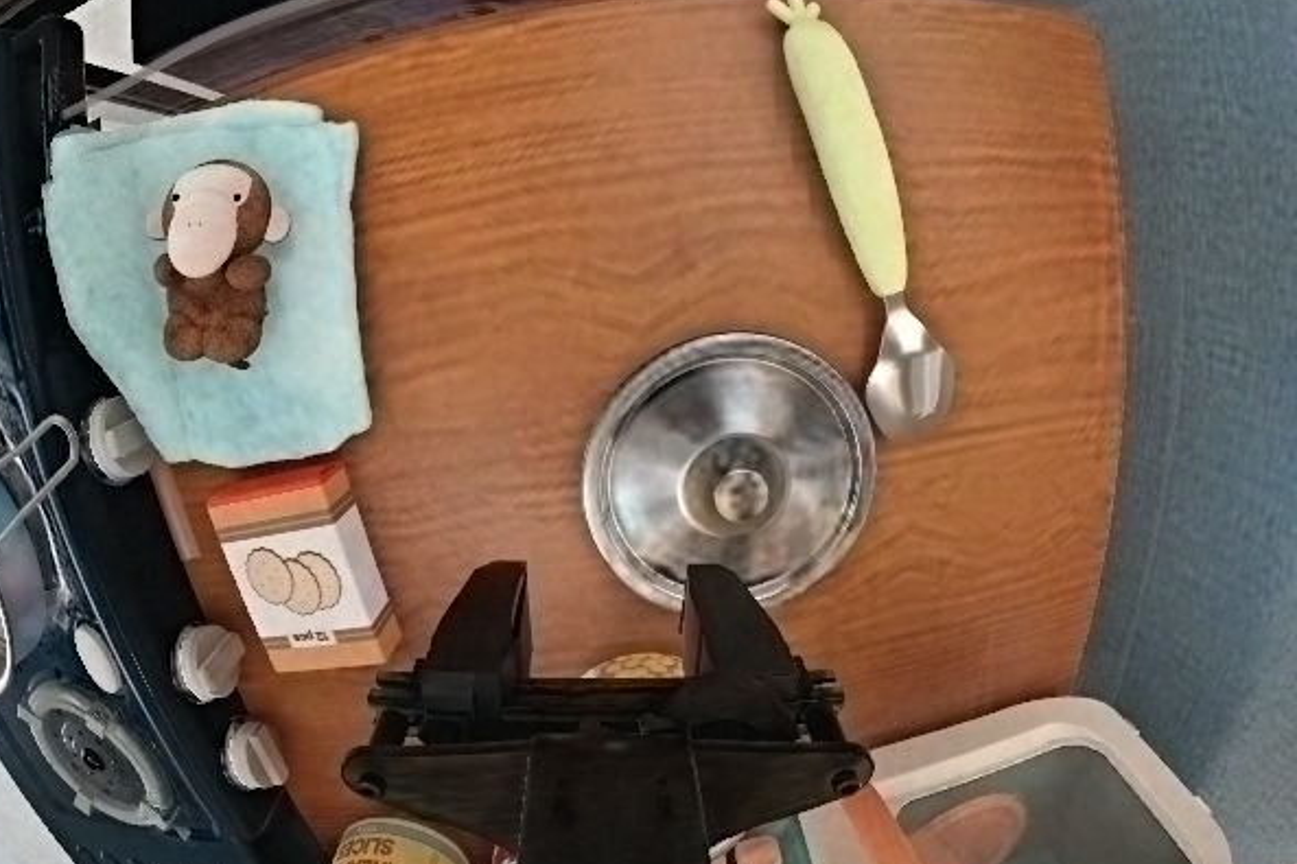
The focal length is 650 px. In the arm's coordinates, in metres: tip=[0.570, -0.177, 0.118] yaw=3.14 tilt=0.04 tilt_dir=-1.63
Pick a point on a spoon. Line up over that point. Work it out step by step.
Spoon: at (900, 375)
Where the gripper would land: (604, 533)
Gap right in the picture ≈ 0.094 m
Gap up in the picture ≈ 0.055 m
Picture right, in the arm's axes = (cos(yaw), sin(yaw)) = (cos(3.14), sin(3.14)) = (-1.000, 0.002)
Picture up, in the arm's axes = (-sin(yaw), cos(yaw)) = (-0.002, -1.000)
Move = gap right × picture right + gap up × picture up = 0.094 × (-1.000, 0.002) + 0.055 × (-0.002, -1.000) = (-0.094, -0.055) m
Goal = tip + move = (0.570, -0.177) + (-0.094, -0.055) = (0.476, -0.232) m
Distance to move = √((-0.094)² + (-0.055)²) = 0.109 m
Lined up already (within 0.02 m)? 0.109 ≥ 0.02, so no
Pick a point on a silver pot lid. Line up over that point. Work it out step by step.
Silver pot lid: at (740, 477)
Where the gripper would land: (604, 533)
Gap right in the picture ≈ 0.042 m
Gap up in the picture ≈ 0.022 m
Picture right, in the arm's axes = (cos(yaw), sin(yaw)) = (cos(3.14), sin(3.14)) = (-1.000, 0.002)
Picture up, in the arm's axes = (-sin(yaw), cos(yaw)) = (-0.002, -1.000)
Move = gap right × picture right + gap up × picture up = 0.042 × (-1.000, 0.002) + 0.022 × (-0.002, -1.000) = (-0.042, -0.022) m
Goal = tip + move = (0.570, -0.177) + (-0.042, -0.022) = (0.528, -0.199) m
Distance to move = √((-0.042)² + (-0.022)²) = 0.047 m
Lined up already (within 0.02 m)? 0.047 ≥ 0.02, so no
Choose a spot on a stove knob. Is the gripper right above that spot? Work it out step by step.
Stove knob: at (211, 650)
Where the gripper would land: (604, 533)
Gap right in the picture ≈ -0.152 m
Gap up in the picture ≈ -0.048 m
Picture right, in the arm's axes = (cos(yaw), sin(yaw)) = (cos(3.14), sin(3.14)) = (-1.000, 0.002)
Picture up, in the arm's axes = (-sin(yaw), cos(yaw)) = (-0.002, -1.000)
Move = gap right × picture right + gap up × picture up = -0.152 × (-1.000, 0.002) + (-0.048) × (-0.002, -1.000) = (0.152, 0.048) m
Goal = tip + move = (0.570, -0.177) + (0.152, 0.048) = (0.722, -0.129) m
Distance to move = √(0.152² + 0.048²) = 0.159 m
Lined up (within 0.02 m)? 0.159 ≥ 0.02, so no
